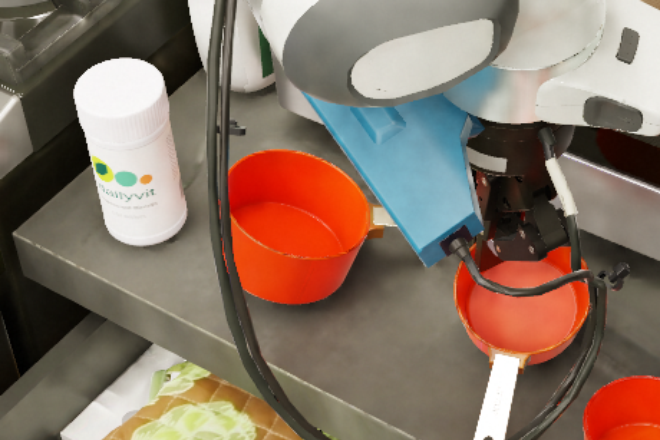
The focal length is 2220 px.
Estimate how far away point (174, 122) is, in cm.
144.4
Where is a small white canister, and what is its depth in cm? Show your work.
Position in the image: (148, 162)
Edge pixels: (99, 192), (179, 174)
Apparent size = √((179 − 99)² + (192 − 174)²) = 82 px
Real size ≈ 4.9 cm
Distance from the camera = focal length × real size / apparent size = 2220 × 4.9 / 82 = 132.7 cm
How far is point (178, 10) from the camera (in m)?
1.451
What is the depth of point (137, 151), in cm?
130.7
